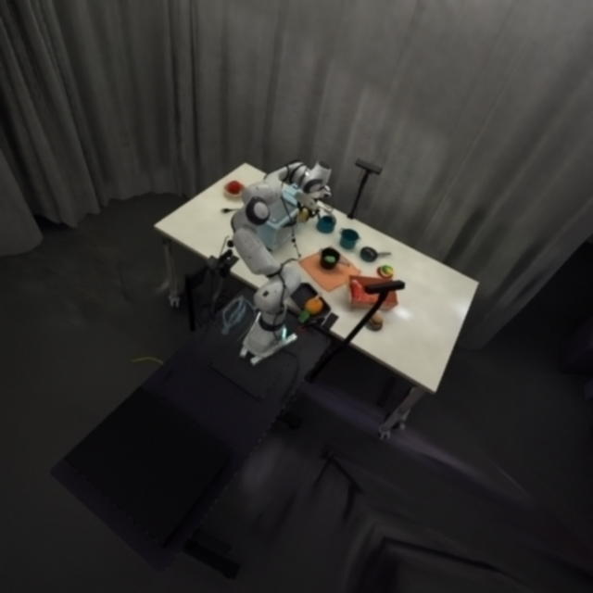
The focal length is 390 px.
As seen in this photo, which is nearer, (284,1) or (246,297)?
(246,297)

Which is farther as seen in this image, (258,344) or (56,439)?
(56,439)

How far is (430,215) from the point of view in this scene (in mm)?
2462

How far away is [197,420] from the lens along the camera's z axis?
1.66m

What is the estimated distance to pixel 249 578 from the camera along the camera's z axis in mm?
1984

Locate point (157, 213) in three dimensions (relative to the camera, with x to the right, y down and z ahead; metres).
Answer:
(-1.269, -0.755, 3.529)

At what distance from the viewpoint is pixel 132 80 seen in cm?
289.5

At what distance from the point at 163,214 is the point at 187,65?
1264mm

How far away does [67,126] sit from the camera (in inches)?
108.65

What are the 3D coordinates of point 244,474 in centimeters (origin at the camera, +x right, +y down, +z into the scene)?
(-30.8, 105.1, 228.4)

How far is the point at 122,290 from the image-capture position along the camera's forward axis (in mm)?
2953

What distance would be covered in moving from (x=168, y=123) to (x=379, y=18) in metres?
1.88

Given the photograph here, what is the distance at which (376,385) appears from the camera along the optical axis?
278.6 cm

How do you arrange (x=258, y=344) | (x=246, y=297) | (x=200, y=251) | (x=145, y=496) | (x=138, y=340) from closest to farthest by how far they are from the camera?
(x=145, y=496) → (x=258, y=344) → (x=246, y=297) → (x=200, y=251) → (x=138, y=340)

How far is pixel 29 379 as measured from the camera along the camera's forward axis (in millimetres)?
2431

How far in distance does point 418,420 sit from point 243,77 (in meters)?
2.67

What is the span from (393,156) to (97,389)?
2340 mm
